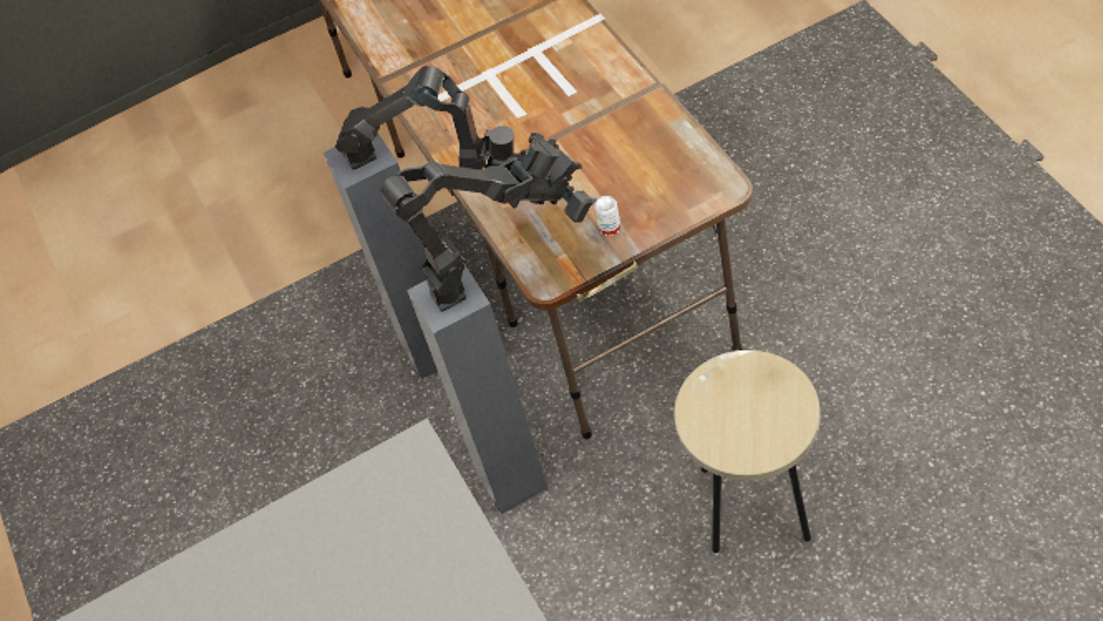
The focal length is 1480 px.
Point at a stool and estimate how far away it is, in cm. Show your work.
Location: (758, 432)
Edges: (690, 456), (814, 440)
Apparent size = sqrt((814 - 690)^2 + (456 - 440)^2) = 125 px
Actual size: about 28.3 cm
Distance = focal length * actual size / apparent size = 1480 * 28.3 / 125 = 335.1 cm
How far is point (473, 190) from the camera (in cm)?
306.4
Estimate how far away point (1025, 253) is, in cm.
415.4
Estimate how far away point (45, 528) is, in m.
4.02
